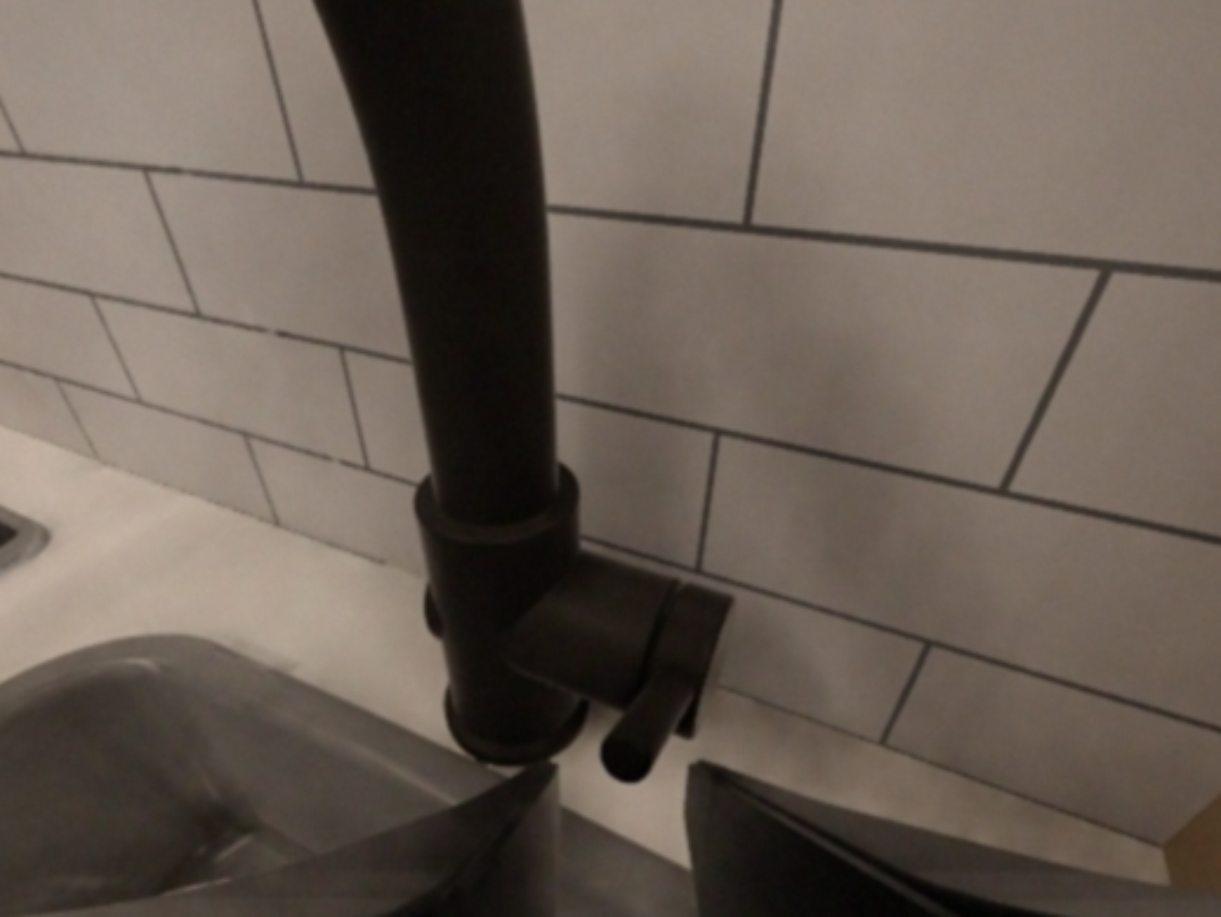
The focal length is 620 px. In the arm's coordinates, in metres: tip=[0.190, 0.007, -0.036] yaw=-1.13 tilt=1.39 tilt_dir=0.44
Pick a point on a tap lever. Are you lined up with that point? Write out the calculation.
Tap lever: pixel (701, 651)
Spot straight below the gripper: (615, 900)
Gap right in the picture ≈ 0.014 m
Gap up in the picture ≈ 0.021 m
Picture right, in the arm's axes = (cos(yaw), sin(yaw)) = (cos(-1.13), sin(-1.13)) = (0.427, -0.904)
Picture up, in the arm's axes = (-sin(yaw), cos(yaw)) = (0.904, 0.427)
Move = gap right × picture right + gap up × picture up = 0.014 × (0.427, -0.904) + 0.021 × (0.904, 0.427) = (0.025, -0.004) m
Goal = tip + move = (0.190, 0.007) + (0.025, -0.004) = (0.215, 0.003) m
Distance to move = √(0.025² + (-0.004)²) = 0.025 m
Lined up (within 0.02 m)? 0.025 ≥ 0.02, so no
